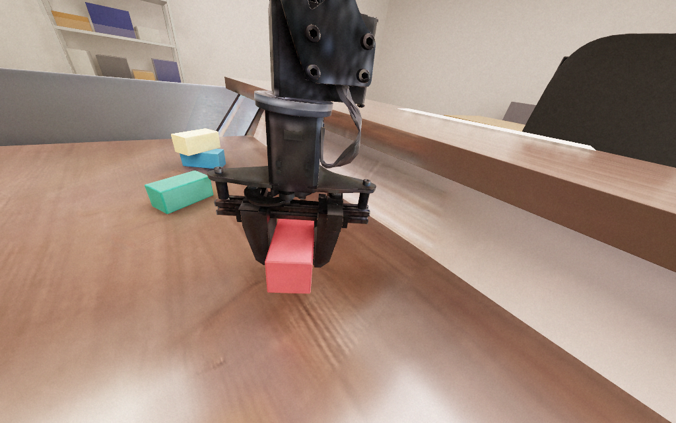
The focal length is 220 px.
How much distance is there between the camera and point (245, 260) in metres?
0.21

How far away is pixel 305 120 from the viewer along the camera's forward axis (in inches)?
4.22

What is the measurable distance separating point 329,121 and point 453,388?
25.3 cm

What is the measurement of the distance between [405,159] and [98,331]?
248 millimetres

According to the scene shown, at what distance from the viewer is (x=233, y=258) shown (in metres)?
0.21

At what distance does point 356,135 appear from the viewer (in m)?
0.22

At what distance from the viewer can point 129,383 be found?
120 millimetres

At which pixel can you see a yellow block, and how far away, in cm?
(206, 139), 35.0 cm

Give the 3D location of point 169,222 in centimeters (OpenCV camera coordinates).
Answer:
(-18.4, 1.2, 23.8)

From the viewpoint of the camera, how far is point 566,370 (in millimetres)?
157

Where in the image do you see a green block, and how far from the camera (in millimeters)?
(169, 188), 242 millimeters

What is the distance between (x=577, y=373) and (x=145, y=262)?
1.147ft

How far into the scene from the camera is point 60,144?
0.37 m

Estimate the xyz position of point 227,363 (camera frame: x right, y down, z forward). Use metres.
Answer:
(-0.068, 0.094, 0.134)

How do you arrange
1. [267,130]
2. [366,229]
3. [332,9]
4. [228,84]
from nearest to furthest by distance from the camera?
[332,9] < [267,130] < [366,229] < [228,84]

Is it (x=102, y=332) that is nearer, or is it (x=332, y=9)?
(x=332, y=9)

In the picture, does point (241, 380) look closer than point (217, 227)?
Yes

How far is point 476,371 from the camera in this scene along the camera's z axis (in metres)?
0.15

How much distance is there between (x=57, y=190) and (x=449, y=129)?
1.502 feet
